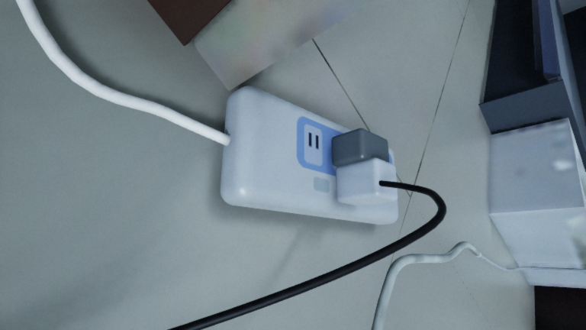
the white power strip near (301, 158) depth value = 9.3 in.
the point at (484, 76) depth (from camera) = 32.4 in.
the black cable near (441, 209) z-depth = 6.4 in.
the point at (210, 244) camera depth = 8.1 in.
